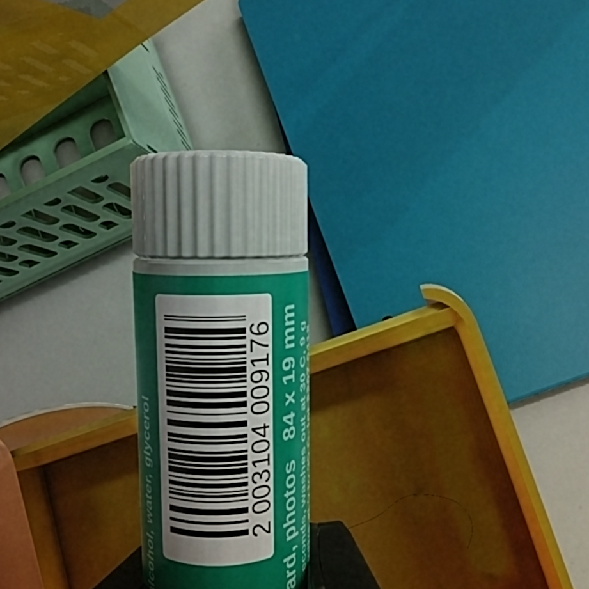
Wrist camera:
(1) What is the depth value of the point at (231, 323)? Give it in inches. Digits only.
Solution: 2.5
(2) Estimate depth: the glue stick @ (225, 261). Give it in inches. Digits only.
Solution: 2.4
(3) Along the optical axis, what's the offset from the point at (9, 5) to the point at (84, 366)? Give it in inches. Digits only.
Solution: 5.8
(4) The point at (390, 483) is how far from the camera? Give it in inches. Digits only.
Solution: 8.2
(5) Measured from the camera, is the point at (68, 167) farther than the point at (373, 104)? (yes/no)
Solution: No.
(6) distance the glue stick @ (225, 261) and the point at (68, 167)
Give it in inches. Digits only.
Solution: 8.6
